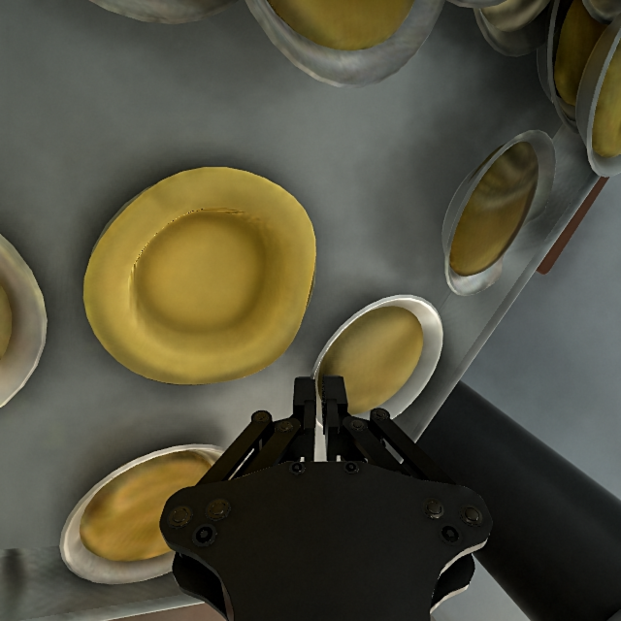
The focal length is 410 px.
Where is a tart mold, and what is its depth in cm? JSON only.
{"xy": [471, 262], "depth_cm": 18.4}
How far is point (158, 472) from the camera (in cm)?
15.8
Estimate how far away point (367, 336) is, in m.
0.177
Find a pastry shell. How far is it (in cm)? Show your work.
Location: (171, 284)
Opposite edges: (170, 384), (231, 168)
Span in pixels = sqrt((231 - 170)^2 + (384 - 168)^2) = 224 px
Real span ≈ 7.3 cm
Depth = focal length * real span / span in pixels = 410 * 7.3 / 224 = 13.4 cm
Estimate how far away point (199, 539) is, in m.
0.104
